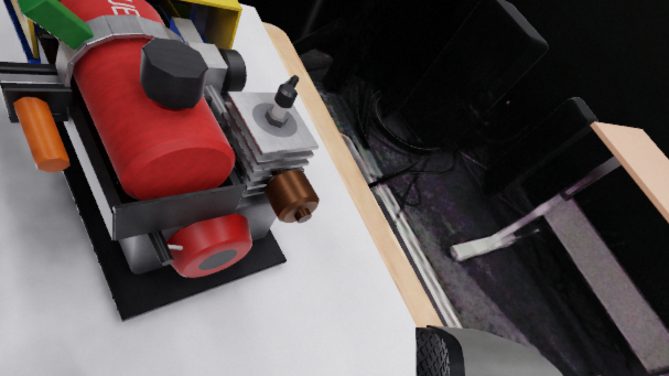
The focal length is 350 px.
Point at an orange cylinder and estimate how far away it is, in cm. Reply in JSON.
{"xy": [40, 127], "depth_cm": 19.5}
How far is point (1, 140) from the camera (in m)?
0.287
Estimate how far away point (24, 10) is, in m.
0.173
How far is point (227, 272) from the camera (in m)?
0.318
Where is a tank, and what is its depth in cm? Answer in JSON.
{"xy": [169, 111], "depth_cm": 19.7}
